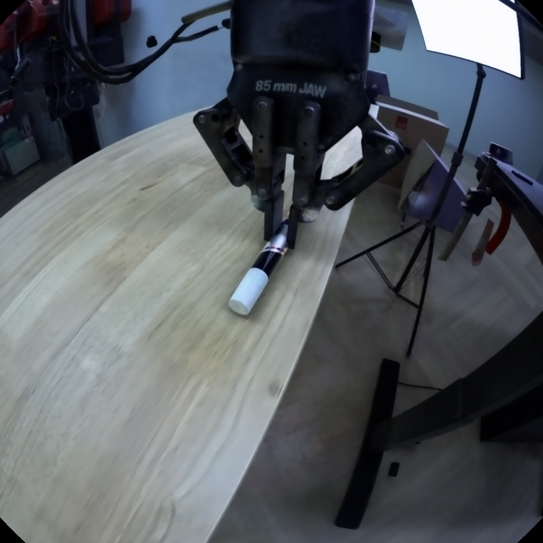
Straight-line distance, the black tripod stand at pixel 431,221 to the point at 115,437: 37 inches.
From the lens, the black tripod stand at pixel 431,221 is about 29 inches away.
Looking at the point at 72,187 and the point at 248,382, what sits nearer the lens is the point at 248,382.
The point at 115,437 appears at a camera distance of 4 inches.
The estimated depth of the point at 312,465 from the camera is 23 inches.
Looking at the point at 400,213 and the point at 443,339, the camera sits closer to the point at 443,339.
